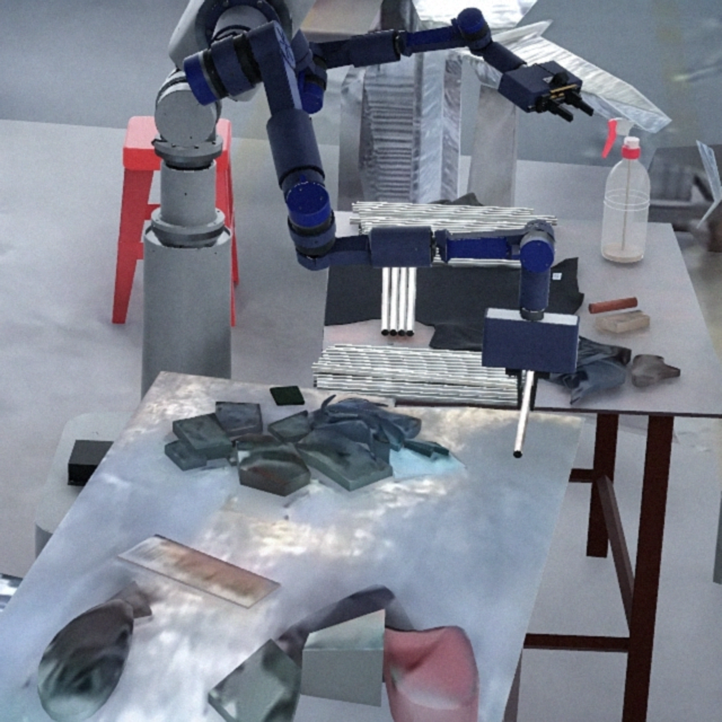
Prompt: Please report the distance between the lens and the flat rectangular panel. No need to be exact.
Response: about 13 ft

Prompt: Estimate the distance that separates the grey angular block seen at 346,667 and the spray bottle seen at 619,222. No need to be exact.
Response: about 6 ft

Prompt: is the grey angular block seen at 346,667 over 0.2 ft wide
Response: yes

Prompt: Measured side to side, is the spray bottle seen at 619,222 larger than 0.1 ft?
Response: yes

